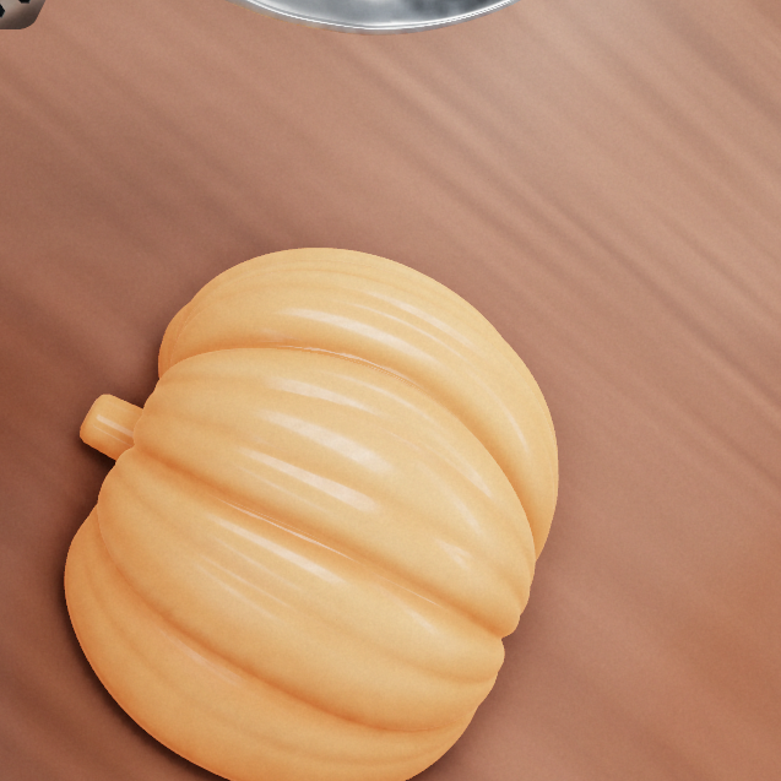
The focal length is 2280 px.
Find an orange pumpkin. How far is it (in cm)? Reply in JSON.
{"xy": [224, 548], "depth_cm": 21.0}
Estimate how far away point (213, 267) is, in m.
0.26
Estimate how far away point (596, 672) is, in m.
0.25
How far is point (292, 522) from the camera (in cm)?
21.2
